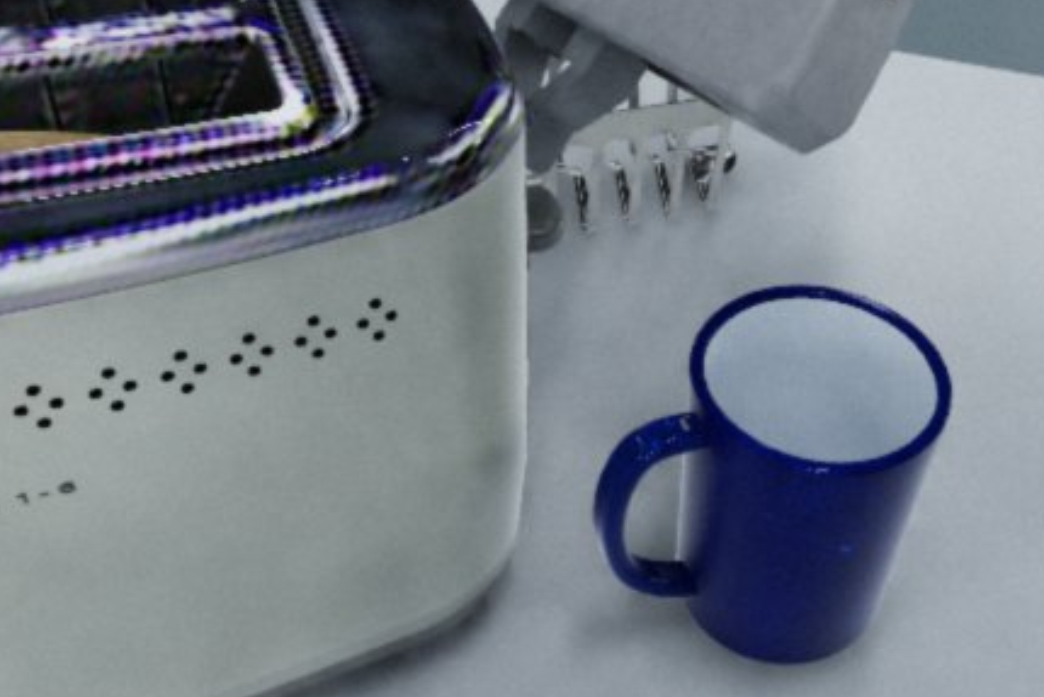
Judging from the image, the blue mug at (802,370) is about 11.4 cm long.
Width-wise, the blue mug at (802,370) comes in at 8.0 cm.
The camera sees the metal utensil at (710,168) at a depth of 56.3 cm.
